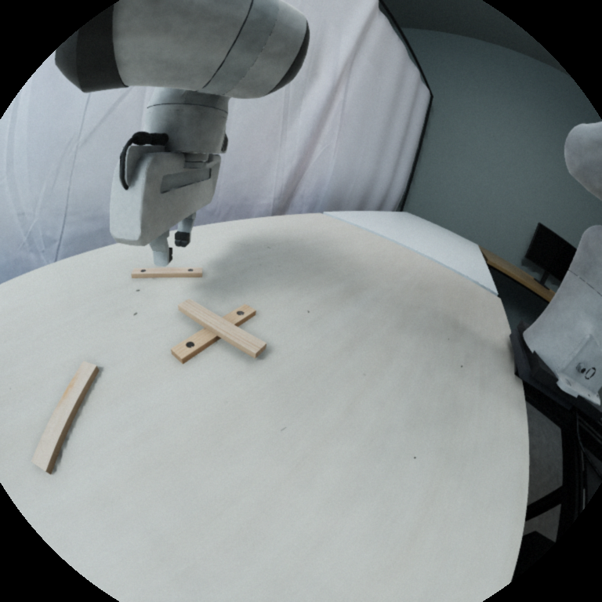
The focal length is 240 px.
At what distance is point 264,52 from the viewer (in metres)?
0.091

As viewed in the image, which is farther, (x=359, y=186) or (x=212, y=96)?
(x=359, y=186)

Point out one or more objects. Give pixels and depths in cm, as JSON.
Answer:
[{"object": "plain wooden stick", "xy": [84, 374], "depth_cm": 14.0}]

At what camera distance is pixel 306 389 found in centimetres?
20.1

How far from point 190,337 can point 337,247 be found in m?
0.417

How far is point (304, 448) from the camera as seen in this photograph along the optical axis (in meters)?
0.153

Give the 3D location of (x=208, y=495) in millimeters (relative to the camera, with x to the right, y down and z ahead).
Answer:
(-57, 121, 109)

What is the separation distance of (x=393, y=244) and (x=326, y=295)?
1.539 ft

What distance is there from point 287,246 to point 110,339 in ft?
1.214

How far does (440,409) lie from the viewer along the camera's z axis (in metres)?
0.201

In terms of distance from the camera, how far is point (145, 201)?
0.466ft

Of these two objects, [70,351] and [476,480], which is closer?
[476,480]

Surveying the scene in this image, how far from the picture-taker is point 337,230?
2.245ft

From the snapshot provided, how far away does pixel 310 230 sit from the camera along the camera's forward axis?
62.1 centimetres

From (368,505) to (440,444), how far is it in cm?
9.3

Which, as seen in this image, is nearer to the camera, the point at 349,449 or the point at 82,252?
the point at 349,449

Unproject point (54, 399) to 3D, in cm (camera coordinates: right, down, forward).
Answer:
(-20.6, 8.2, 11.4)

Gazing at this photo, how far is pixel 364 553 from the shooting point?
8.8 cm
